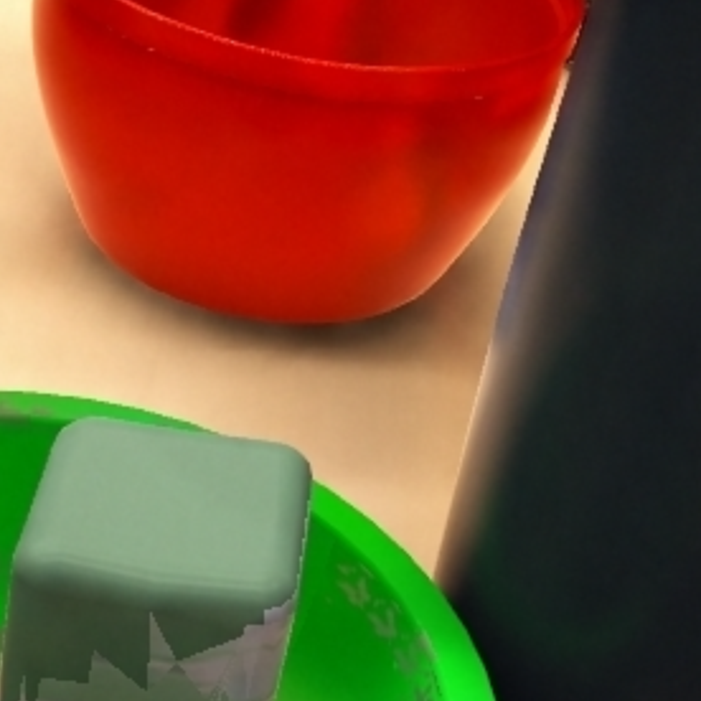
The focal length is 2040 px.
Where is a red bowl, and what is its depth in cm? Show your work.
Location: (293, 128)
Opposite edges: (33, 43), (543, 128)
Span in pixels = √((543 − 33)² + (128 − 43)²) = 517 px
Actual span ≈ 12.3 cm
Distance = focal length × actual span / span in pixels = 2040 × 12.3 / 517 = 48.5 cm
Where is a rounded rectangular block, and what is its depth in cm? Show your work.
Location: (181, 562)
Opposite edges: (5, 618), (284, 658)
Span in pixels = √((284 − 5)² + (658 − 618)²) = 282 px
Actual span ≈ 3.4 cm
Distance = focal length × actual span / span in pixels = 2040 × 3.4 / 282 = 24.6 cm
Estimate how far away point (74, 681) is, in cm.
25.1
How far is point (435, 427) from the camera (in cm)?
47.8
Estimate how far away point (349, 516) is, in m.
0.339
